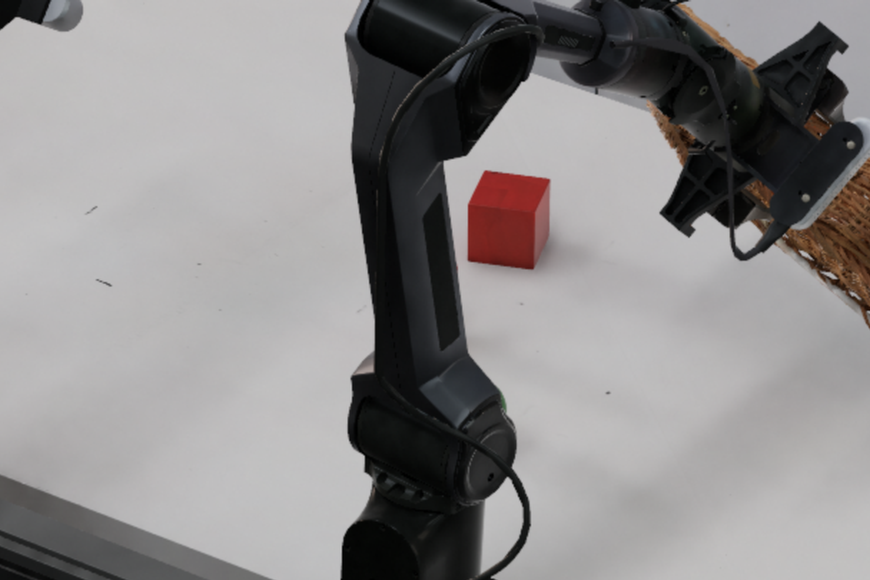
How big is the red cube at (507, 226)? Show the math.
Actual size ≈ 6.7 cm
Opposite edges: (502, 266), (514, 174)
Size in the image = √((514 − 502)² + (266 − 174)²) = 93 px
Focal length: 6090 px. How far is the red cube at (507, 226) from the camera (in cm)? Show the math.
Depth = focal length × actual size ÷ size in the image = 6090 × 6.7 ÷ 93 = 438.7 cm
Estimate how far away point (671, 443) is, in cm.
420.4
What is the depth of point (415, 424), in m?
3.813
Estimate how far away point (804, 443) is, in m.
4.208
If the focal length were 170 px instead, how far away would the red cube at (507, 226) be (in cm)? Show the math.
Depth = focal length × actual size ÷ size in the image = 170 × 6.7 ÷ 93 = 12.2 cm
